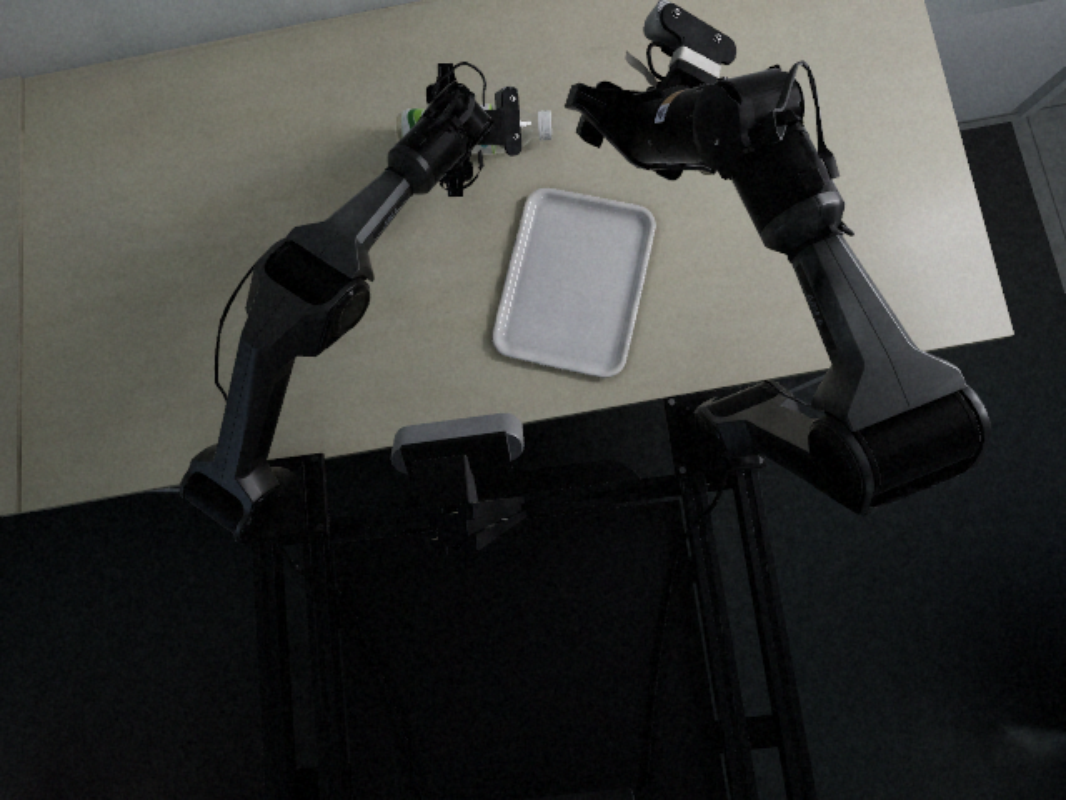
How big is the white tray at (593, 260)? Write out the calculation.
Real size ≈ 26.3 cm
Edge pixels: (554, 367), (592, 196)
Apparent size = √((592 − 554)² + (367 − 196)²) = 175 px
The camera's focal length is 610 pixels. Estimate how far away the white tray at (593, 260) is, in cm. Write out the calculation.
Depth = focal length × real size / apparent size = 610 × 26.3 / 175 = 91.7 cm
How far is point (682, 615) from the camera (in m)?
0.836
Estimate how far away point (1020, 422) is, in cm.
156.6
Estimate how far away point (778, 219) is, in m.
0.416
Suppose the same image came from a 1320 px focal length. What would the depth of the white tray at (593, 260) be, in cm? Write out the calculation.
Depth = focal length × real size / apparent size = 1320 × 26.3 / 175 = 198.4 cm
